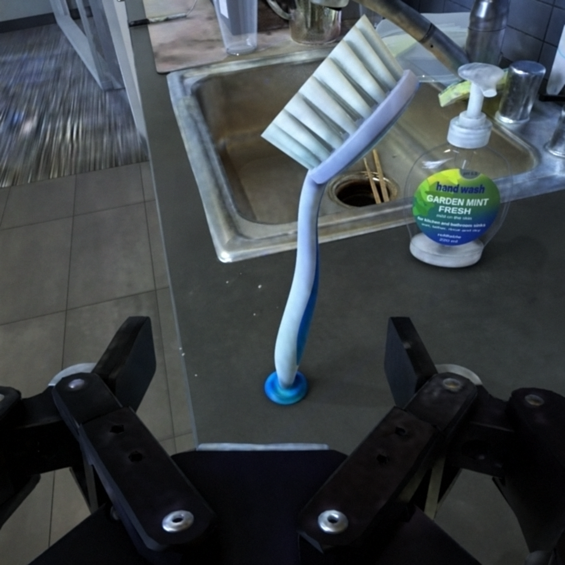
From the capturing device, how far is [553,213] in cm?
50.4

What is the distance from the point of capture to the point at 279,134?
0.678ft

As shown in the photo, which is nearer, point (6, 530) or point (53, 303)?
point (6, 530)

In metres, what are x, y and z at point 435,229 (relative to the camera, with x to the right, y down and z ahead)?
(0.131, -0.045, 0.423)

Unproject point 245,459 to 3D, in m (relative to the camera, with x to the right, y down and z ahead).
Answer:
(-0.008, 0.038, 0.106)

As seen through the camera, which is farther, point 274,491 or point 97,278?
point 97,278

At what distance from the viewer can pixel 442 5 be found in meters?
0.965

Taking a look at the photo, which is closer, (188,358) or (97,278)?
(188,358)

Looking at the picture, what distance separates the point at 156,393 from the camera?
1.417 meters

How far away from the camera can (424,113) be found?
825 millimetres

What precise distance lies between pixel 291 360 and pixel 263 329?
0.088 meters

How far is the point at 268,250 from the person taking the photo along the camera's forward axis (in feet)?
1.585

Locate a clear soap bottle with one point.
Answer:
[462,179]

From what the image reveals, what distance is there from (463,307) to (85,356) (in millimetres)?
1369

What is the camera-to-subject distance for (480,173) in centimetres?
38.4

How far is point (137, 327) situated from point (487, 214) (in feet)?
1.099

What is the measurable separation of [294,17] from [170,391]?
39.53 inches

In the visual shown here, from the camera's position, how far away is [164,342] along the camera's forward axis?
1559 millimetres
